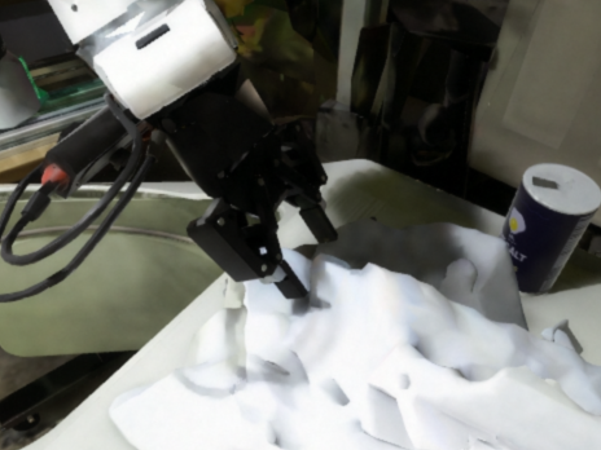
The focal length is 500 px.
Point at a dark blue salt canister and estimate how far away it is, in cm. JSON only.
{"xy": [547, 247], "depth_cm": 54.5}
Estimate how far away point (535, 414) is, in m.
0.328
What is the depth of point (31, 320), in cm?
88.4
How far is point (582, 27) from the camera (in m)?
1.512
